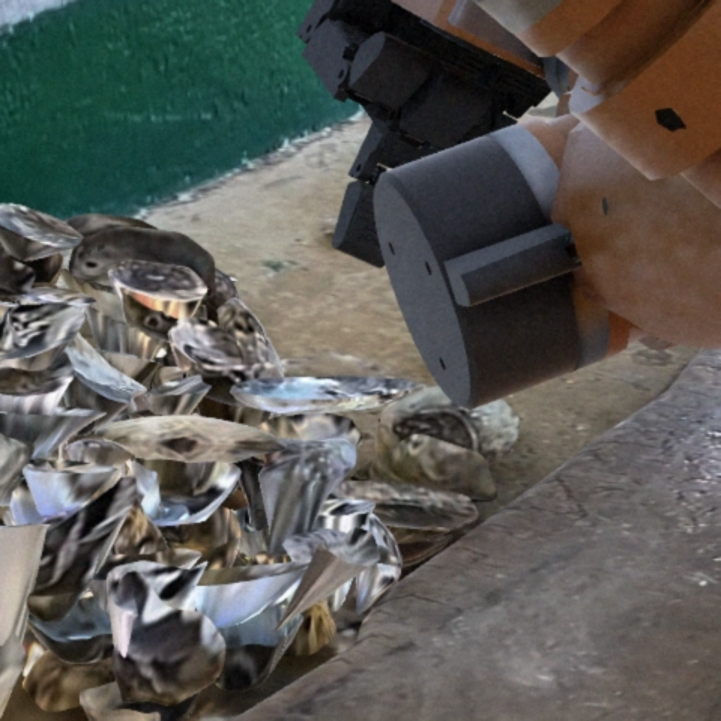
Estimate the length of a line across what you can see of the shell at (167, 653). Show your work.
Real size ≈ 4.6 cm
Edges: (162, 565), (171, 705)
Size in pixels = √((171 - 162)² + (705 - 565)²) = 140 px
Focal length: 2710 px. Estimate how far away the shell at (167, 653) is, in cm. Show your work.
Depth = focal length · real size / size in pixels = 2710 · 4.6 / 140 = 89.0 cm
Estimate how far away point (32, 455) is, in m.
0.936
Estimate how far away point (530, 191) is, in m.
0.799
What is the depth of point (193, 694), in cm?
87.0
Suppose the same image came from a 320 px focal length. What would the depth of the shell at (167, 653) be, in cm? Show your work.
Depth = focal length · real size / size in pixels = 320 · 4.6 / 140 = 10.5 cm
